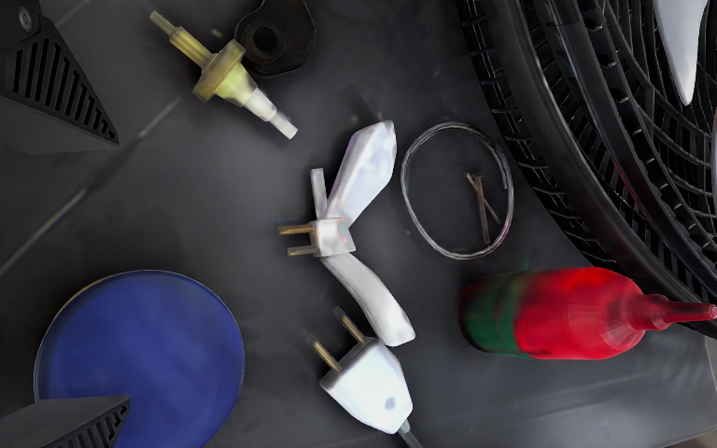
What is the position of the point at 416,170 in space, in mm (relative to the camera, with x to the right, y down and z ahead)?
(30, -28, 325)

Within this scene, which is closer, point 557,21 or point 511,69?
point 557,21

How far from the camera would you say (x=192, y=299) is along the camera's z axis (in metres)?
0.225

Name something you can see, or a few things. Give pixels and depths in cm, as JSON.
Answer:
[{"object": "yellow disc", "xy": [224, 65], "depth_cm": 25.7}, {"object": "fan blades", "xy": [682, 18], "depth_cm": 25.0}, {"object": "black fan grille", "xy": [591, 46], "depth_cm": 23.0}, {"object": "white power plug", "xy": [373, 394], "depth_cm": 28.9}]

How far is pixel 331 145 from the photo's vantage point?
0.999 ft

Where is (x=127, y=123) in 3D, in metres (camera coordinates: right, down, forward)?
(-0.097, -0.042, 0.264)

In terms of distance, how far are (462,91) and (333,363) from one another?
16.1cm

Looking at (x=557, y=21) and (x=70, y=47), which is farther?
(x=70, y=47)

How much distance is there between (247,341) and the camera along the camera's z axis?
11.05 inches

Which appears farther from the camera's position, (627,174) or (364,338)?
(364,338)

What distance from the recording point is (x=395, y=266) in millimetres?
315

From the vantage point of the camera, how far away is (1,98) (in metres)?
0.135

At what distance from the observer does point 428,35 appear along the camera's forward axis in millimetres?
333

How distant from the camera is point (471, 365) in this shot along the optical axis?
0.332 metres

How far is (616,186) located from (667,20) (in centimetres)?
14.4

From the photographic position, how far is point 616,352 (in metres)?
0.261

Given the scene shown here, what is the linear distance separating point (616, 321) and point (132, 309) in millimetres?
185

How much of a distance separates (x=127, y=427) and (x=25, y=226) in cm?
9.1
